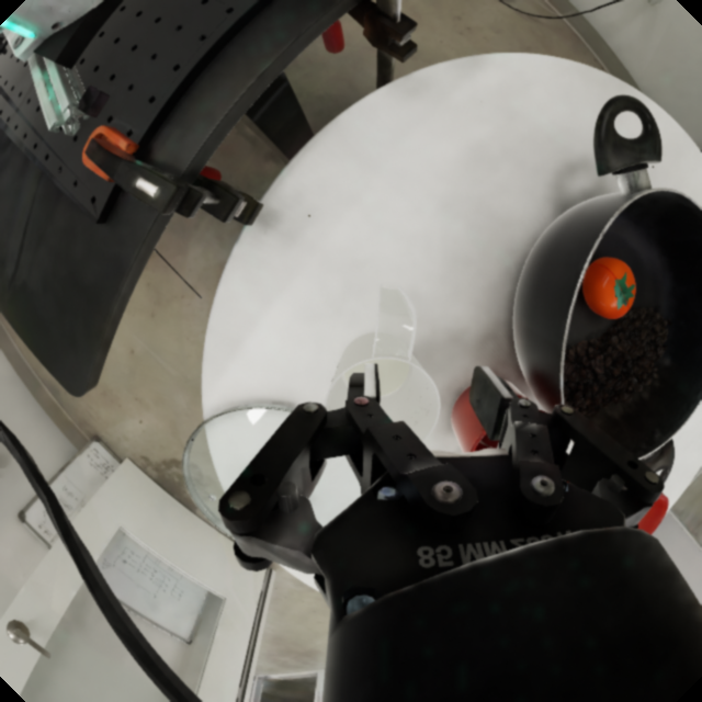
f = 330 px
[INFO] z offset the spot at pixel [230, 35] from the spot at pixel [437, 451]: 1.2 in
[INFO] more distant of the spot at pixel [304, 349] / the spot at pixel [242, 86]: the spot at pixel [304, 349]
[INFO] the spot at pixel [546, 106] or the spot at pixel [653, 272] in front: the spot at pixel [546, 106]
[INFO] depth reading for the spot at pixel [57, 421]: 45.0 in
